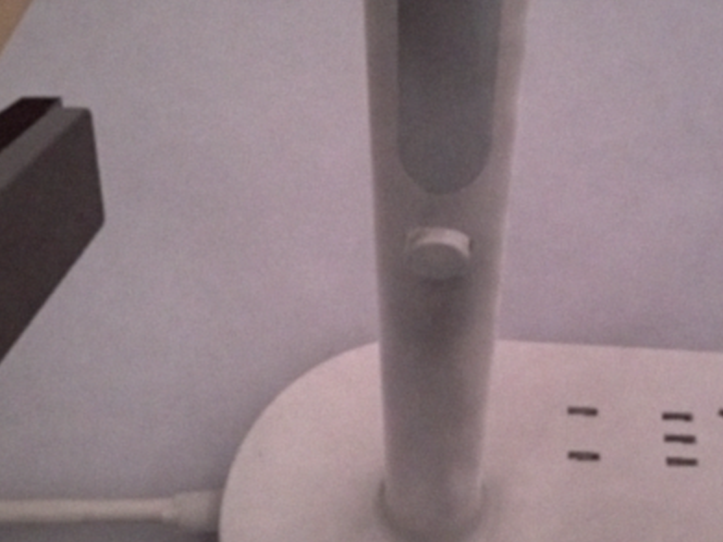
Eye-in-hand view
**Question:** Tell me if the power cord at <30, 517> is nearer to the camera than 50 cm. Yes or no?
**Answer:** yes

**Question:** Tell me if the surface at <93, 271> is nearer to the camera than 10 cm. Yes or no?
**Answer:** no

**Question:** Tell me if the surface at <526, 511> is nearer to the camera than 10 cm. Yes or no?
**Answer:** no

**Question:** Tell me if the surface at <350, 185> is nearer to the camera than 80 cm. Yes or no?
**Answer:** yes

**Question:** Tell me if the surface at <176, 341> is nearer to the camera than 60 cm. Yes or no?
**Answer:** yes

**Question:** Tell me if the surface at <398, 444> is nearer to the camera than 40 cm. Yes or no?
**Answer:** yes

